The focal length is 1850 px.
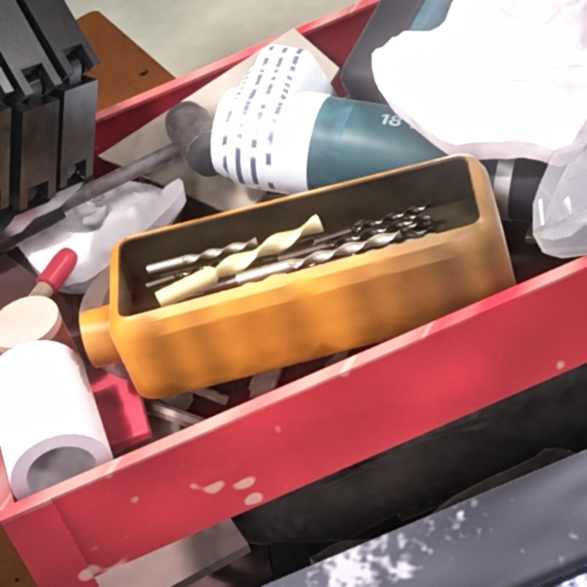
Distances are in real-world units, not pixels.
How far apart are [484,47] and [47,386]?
1.089 feet

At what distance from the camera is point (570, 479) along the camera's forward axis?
0.768 metres

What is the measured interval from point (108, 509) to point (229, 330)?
0.394ft

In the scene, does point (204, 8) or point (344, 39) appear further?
point (204, 8)

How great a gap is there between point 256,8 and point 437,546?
1.934 metres

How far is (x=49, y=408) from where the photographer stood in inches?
40.00

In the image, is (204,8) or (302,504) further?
(204,8)

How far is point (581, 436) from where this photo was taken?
133.4 centimetres

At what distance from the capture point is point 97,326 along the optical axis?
1.057 meters

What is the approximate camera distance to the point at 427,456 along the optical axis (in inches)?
52.68

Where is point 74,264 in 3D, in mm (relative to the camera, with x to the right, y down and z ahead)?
(-137, -18, 1160)

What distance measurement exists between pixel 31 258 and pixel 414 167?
0.272 m

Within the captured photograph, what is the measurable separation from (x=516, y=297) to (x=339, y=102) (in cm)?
18.7

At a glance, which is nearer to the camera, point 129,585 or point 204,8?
point 129,585

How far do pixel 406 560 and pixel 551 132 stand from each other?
1.264 feet

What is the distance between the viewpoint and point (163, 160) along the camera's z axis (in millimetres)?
1193

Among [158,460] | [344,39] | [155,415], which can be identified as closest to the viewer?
[158,460]

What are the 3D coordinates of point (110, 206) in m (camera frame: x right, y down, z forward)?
(-0.118, -0.056, 1.195)

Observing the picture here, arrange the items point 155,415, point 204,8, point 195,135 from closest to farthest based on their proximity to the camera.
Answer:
point 155,415 < point 195,135 < point 204,8

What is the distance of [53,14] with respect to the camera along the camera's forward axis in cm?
108.5

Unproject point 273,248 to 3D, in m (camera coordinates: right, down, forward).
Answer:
(-0.011, -0.026, 1.069)

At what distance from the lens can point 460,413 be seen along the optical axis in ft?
3.493

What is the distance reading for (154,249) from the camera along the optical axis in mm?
1097
